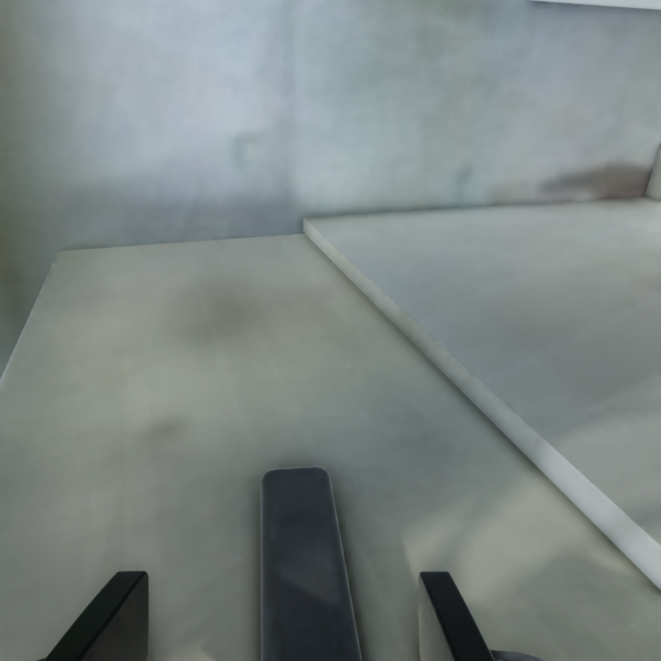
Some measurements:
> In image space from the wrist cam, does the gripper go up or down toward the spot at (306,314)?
Up.
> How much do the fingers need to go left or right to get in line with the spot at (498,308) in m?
Right: 0.107 meters.
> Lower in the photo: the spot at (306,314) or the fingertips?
The fingertips.
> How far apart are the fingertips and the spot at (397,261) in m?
~0.269 meters.
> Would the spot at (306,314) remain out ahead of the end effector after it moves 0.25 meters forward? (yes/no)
No.
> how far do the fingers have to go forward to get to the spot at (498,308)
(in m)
~0.168 meters.
